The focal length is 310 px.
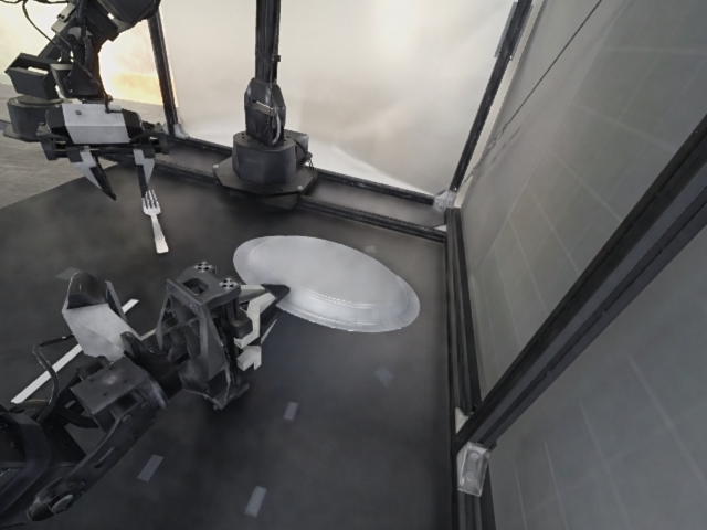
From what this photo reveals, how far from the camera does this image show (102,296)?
10.48 inches

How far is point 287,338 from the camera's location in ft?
1.318

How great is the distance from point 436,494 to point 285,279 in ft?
0.845

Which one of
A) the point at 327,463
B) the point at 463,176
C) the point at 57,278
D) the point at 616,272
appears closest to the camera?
the point at 616,272

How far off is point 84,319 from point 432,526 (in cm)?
33.7

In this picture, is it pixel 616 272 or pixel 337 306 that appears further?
pixel 337 306

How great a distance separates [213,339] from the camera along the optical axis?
23.8cm

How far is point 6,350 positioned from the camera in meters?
0.332

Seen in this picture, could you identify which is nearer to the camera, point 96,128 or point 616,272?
point 616,272

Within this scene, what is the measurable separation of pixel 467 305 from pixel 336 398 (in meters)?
0.272

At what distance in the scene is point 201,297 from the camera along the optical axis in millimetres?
228

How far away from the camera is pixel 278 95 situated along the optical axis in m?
0.585

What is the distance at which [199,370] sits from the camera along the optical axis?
242 millimetres

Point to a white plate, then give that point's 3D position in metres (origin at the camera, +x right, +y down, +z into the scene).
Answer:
[349, 286], at (-0.005, 0.027, 0.394)

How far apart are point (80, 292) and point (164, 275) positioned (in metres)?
0.214

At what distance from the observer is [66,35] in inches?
14.50

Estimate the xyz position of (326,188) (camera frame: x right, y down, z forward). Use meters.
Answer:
(-0.067, -0.189, 0.776)

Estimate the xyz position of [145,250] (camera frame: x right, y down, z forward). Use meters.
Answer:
(-0.325, -0.023, 0.492)
